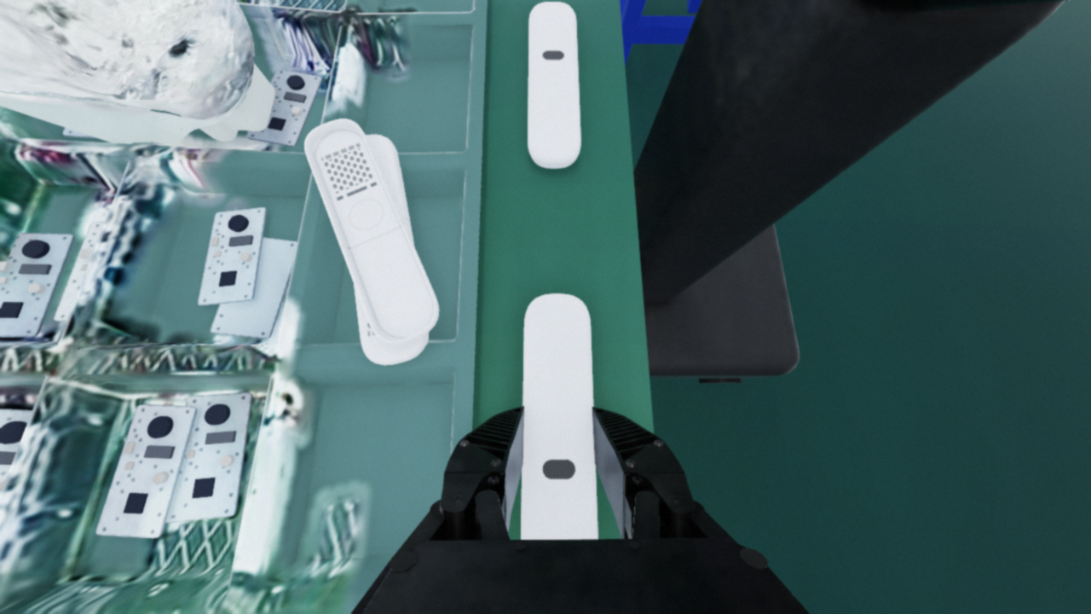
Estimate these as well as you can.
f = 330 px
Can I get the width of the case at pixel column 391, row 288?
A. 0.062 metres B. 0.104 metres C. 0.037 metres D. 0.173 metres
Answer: C
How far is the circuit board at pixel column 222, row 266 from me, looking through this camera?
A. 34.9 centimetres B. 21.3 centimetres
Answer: B
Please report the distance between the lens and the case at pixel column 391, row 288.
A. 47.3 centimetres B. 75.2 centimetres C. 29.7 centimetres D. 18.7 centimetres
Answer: D
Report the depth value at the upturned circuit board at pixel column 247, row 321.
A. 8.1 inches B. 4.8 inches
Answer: A
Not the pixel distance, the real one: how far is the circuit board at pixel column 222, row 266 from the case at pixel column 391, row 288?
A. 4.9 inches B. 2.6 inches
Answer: A
